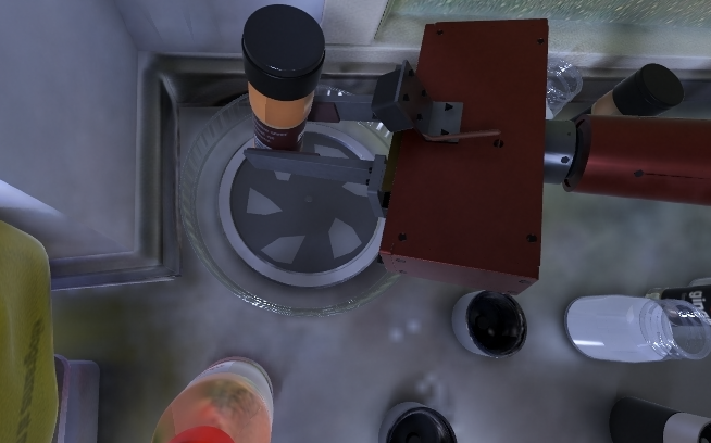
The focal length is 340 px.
<question>Let me know the depth of the small round container at (481, 333). Report lengths in mm. Digits only.</question>
<answer>304</answer>
<question>Measure the small orange spice jar at (295, 47) to the small round container at (481, 333), straight line. Report lengths in mm. Digits only.</question>
<answer>269</answer>
<question>Which has the larger distance to the camera, point (489, 144) or the small orange spice jar at (295, 47)?</question>
<answer>point (489, 144)</answer>
<question>Can you measure point (114, 117) to point (70, 294), in mm? Digits only.</question>
<answer>137</answer>
<question>How far is point (364, 16) from me, looking through this camera, in mm? Digits only.</question>
<answer>268</answer>
<question>So how far is point (406, 95) from point (9, 347), in mm? Digits only.</question>
<answer>198</answer>
<question>Need the farther of point (114, 117) and point (72, 187) from the camera.</question>
<answer>point (114, 117)</answer>
